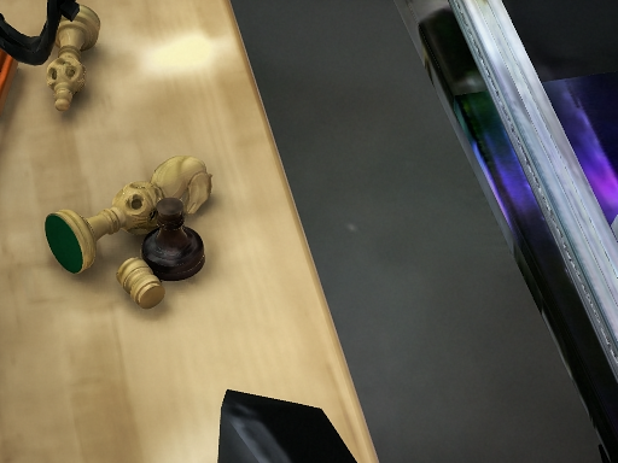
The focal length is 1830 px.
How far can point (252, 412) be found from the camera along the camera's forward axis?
1.909 feet

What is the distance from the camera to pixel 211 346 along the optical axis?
83.4 cm

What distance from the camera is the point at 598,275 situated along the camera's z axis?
1000 mm

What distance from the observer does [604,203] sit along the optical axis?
1.092m

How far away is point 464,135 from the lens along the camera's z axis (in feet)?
3.858

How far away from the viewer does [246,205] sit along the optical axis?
90.5cm

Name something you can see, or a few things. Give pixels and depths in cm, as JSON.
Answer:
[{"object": "broken black chessman", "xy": [161, 252], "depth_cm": 86.1}]

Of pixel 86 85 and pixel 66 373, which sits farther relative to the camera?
pixel 86 85

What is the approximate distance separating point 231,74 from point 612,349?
0.830 ft

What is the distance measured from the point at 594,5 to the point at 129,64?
40.5 centimetres

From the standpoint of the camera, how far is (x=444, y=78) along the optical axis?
3.944 ft

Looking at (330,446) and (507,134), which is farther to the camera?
(507,134)

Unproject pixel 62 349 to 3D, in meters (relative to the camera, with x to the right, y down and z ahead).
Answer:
(-0.112, 0.054, 0.833)

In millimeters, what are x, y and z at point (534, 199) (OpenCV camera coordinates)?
(135, -19, 1094)

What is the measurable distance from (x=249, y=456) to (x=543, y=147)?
1.813 feet

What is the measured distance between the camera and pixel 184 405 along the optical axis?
0.807 metres

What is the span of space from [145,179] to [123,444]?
175 mm

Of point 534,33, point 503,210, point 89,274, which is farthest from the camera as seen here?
point 534,33
